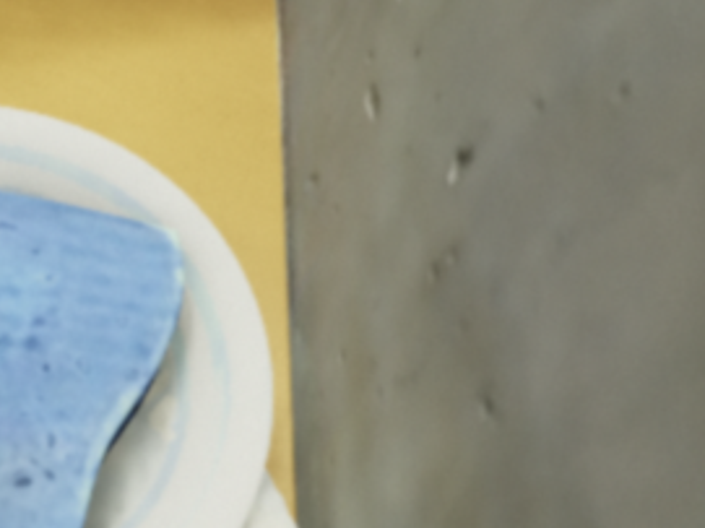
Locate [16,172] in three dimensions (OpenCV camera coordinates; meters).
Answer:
(-0.101, -0.028, 0.278)

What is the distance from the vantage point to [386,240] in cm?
27.6

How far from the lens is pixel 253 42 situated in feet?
1.440

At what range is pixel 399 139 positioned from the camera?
0.931ft

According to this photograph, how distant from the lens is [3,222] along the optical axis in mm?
255

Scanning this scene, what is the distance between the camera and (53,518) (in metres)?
0.221

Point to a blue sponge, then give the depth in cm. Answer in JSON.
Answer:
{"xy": [66, 352], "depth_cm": 24.3}

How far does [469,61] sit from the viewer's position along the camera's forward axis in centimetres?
25.1

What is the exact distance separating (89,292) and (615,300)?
0.140 metres

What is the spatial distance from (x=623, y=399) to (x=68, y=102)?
0.867ft

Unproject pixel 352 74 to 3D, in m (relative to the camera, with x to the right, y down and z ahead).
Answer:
(-0.001, -0.066, 0.338)

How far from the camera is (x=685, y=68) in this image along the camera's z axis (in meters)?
0.172

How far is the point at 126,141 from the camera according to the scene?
0.362m

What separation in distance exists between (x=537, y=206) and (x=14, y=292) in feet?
0.441
